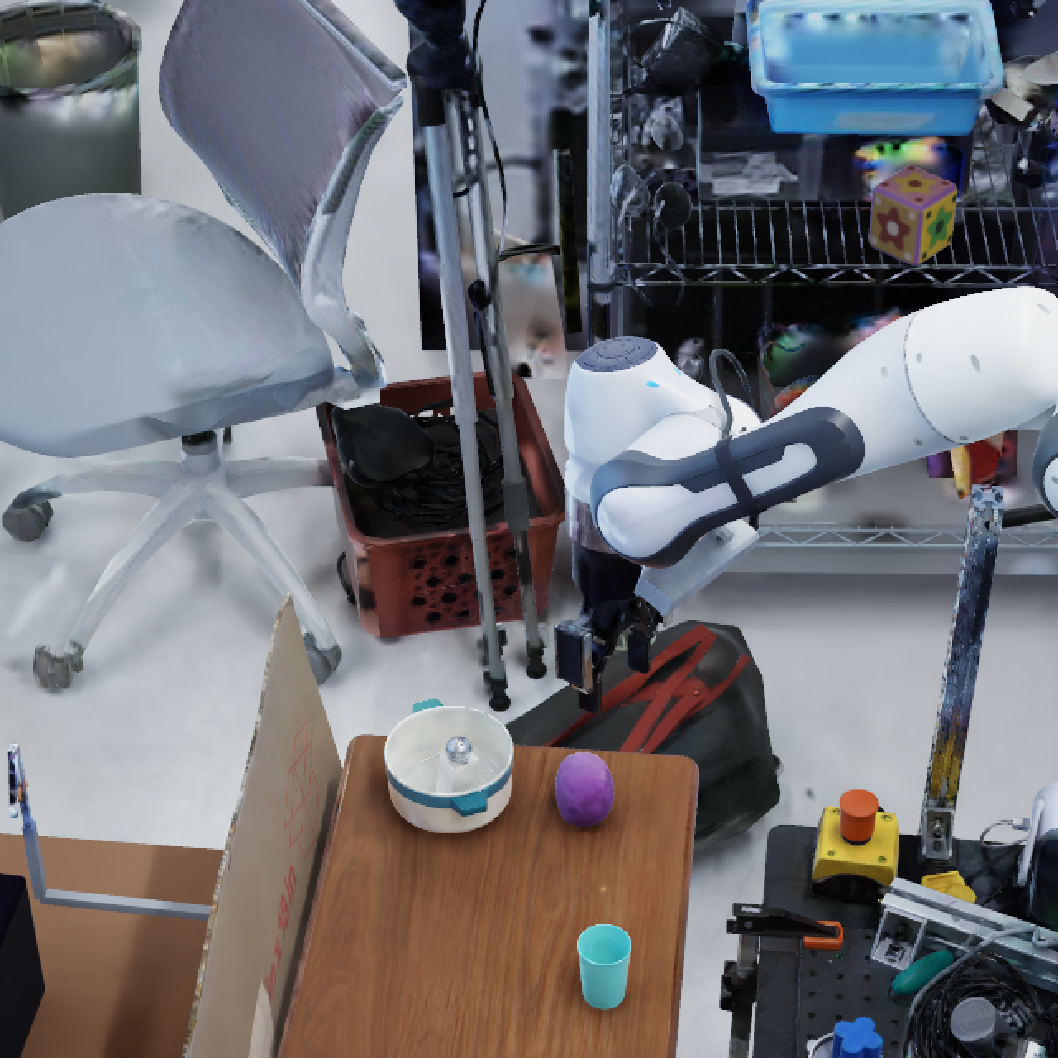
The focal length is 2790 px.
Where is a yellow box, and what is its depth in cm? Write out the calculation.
Pixel: (873, 840)
Edges: (851, 903), (860, 788)
Size in the image = √((860 − 851)² + (903 − 788)²) = 115 px
Physical size ≈ 11.5 cm
Distance from the camera = focal length × physical size / size in the image = 2790 × 11.5 / 115 = 279.0 cm
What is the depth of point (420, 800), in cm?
264.6
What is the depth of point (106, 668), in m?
3.97
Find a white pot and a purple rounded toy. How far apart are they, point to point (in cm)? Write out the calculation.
White pot: at (422, 752), depth ≈ 275.2 cm
Purple rounded toy: at (576, 792), depth ≈ 265.4 cm
Difference across the image ≈ 15.3 cm
Depth difference = 275.2 − 265.4 = 9.8 cm
Distance = √(difference across the image² + depth difference²) = √(15.3² + 9.8²) = 18.2 cm
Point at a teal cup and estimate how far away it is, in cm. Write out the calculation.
Pixel: (610, 977)
Edges: (604, 924), (604, 1010)
Size in the image = 1010 − 924 = 86 px
Physical size ≈ 7.7 cm
Distance from the camera = focal length × physical size / size in the image = 2790 × 7.7 / 86 = 249.8 cm
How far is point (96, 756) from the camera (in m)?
3.83
